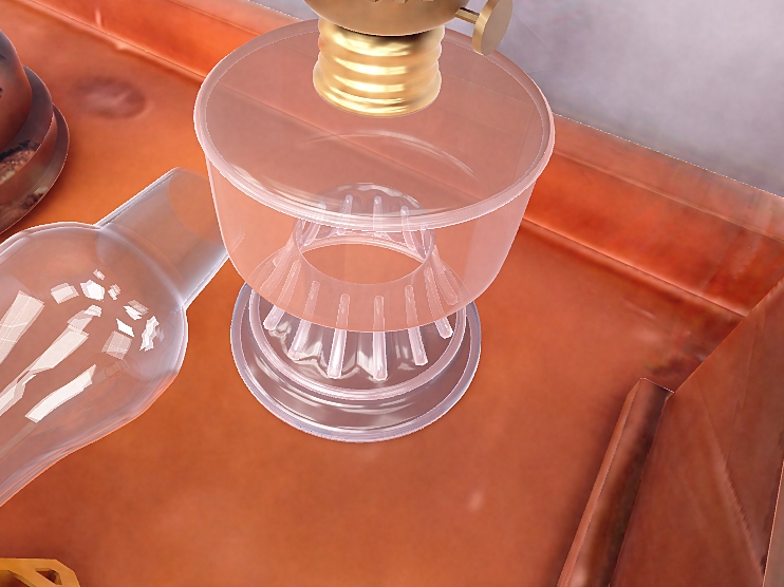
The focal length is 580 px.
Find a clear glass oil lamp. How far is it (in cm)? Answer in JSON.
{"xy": [380, 327], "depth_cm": 11.1}
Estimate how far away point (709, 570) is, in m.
0.080
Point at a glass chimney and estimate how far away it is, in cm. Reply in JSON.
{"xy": [15, 323], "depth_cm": 11.0}
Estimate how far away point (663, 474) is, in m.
0.120
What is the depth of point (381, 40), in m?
0.091
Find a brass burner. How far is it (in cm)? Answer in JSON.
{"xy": [393, 72], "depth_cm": 9.5}
